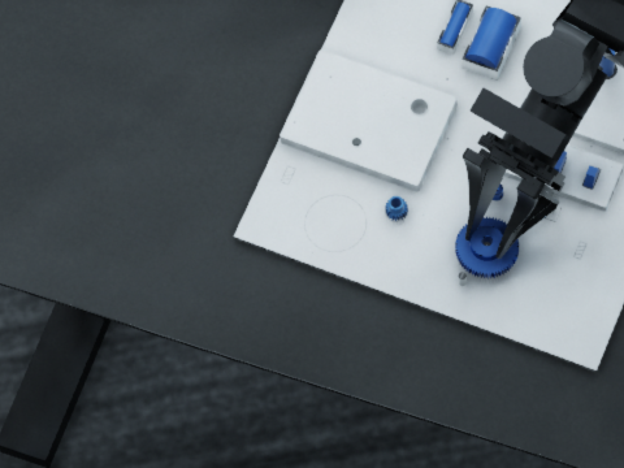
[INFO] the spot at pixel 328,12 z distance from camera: 8.6 feet
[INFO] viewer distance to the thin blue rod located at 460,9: 8.5 feet
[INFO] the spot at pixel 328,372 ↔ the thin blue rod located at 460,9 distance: 1.3 feet
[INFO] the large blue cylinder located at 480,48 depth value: 8.4 feet
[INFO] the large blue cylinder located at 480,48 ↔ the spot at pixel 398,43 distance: 0.3 feet
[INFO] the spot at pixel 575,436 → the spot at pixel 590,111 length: 1.1 feet
